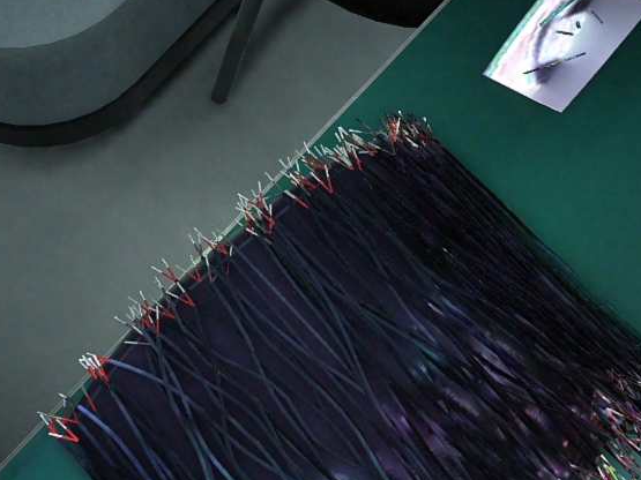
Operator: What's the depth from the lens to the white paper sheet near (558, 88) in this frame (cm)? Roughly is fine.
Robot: 106
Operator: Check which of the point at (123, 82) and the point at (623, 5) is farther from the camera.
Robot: point at (123, 82)
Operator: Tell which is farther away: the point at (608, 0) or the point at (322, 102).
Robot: point at (322, 102)
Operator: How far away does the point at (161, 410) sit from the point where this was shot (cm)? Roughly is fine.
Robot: 94
